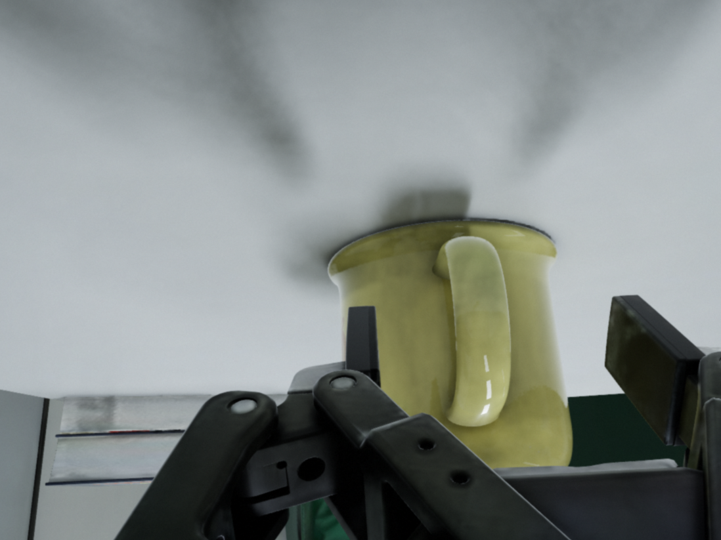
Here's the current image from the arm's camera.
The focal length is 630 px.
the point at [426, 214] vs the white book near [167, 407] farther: the white book near [167, 407]
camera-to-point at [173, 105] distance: 0.153 m
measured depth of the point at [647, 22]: 0.130 m
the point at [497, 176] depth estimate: 0.194 m
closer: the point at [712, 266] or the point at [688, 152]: the point at [688, 152]
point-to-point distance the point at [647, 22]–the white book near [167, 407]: 0.554 m
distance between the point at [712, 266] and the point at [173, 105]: 0.255 m
